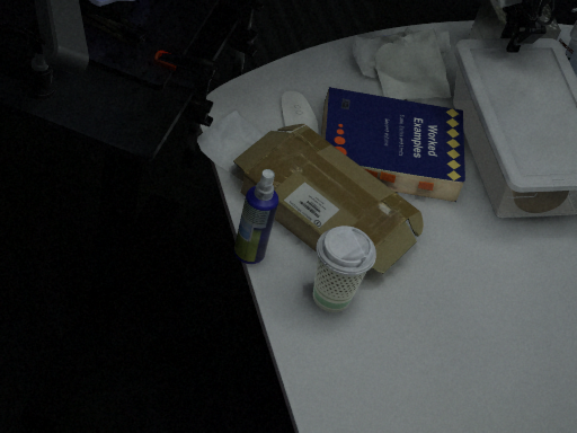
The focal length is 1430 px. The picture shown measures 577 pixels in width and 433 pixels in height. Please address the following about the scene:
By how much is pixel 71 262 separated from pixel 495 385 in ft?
4.029

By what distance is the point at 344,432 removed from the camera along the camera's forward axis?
2071 mm

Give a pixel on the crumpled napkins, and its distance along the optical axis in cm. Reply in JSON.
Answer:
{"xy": [415, 54], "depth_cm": 257.8}

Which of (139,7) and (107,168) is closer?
(139,7)

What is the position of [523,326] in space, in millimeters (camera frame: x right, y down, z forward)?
(373, 174, 2264)

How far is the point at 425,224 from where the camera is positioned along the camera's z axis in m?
2.371

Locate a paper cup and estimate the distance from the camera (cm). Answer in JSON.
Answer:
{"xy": [342, 292], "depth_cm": 216.6}

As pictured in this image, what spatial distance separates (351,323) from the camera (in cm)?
220.6

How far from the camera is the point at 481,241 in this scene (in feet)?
7.770

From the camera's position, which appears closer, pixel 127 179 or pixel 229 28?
pixel 229 28

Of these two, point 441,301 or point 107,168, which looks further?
point 107,168

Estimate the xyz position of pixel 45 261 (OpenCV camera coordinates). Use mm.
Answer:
(-527, 97, 3094)

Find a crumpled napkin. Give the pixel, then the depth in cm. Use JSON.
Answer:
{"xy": [369, 53], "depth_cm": 257.6}

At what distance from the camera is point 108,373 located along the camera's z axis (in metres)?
2.931

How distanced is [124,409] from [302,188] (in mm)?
808

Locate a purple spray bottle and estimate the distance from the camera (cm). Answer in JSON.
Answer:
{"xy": [255, 238], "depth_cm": 219.7}

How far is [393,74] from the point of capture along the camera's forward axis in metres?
2.592

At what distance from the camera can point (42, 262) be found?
3091 mm

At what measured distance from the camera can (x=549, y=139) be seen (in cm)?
238.0

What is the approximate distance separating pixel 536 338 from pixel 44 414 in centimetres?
101.1

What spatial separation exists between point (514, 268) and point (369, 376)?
1.157 feet
